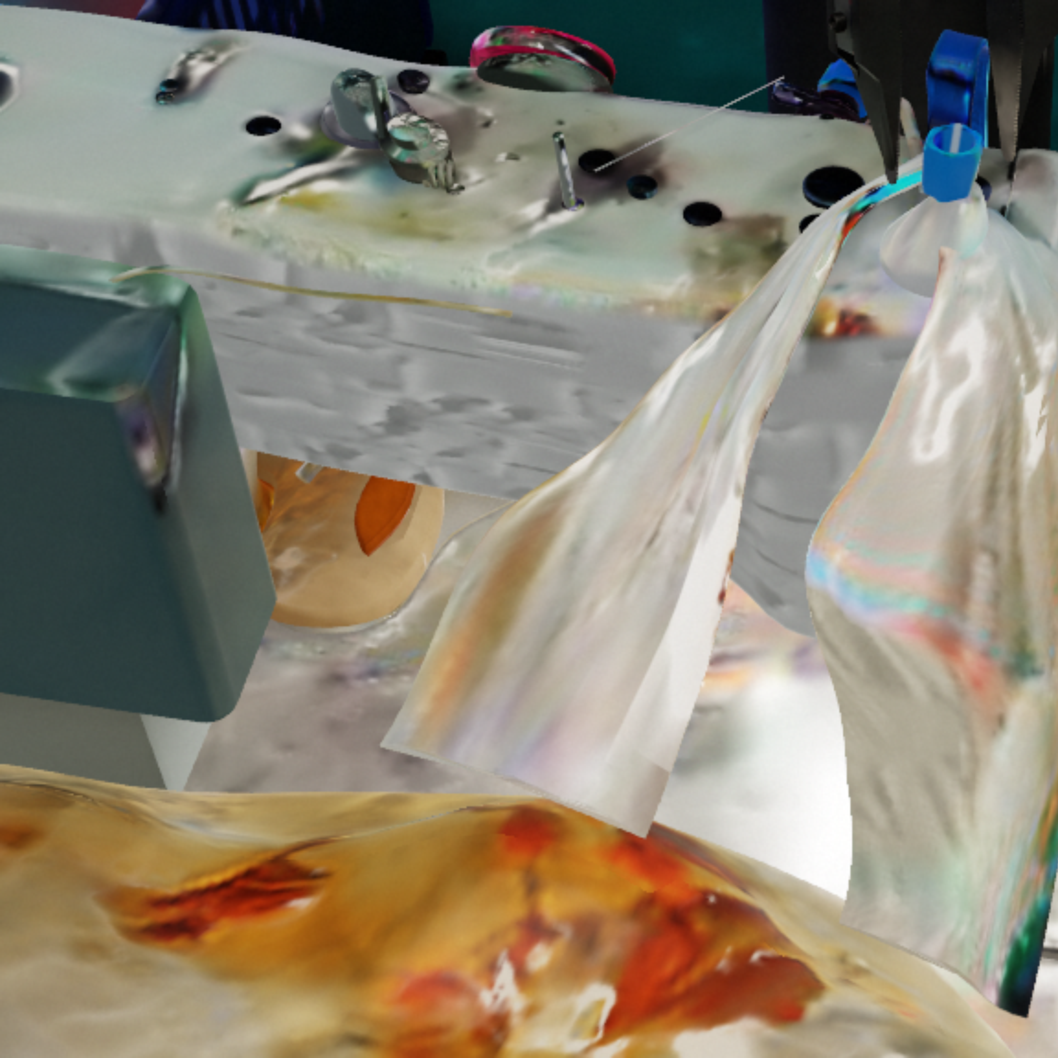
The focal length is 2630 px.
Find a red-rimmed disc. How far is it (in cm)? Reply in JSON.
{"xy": [550, 70], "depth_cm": 76.4}
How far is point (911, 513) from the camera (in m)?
0.664
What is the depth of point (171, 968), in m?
0.670
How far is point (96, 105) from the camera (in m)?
0.776
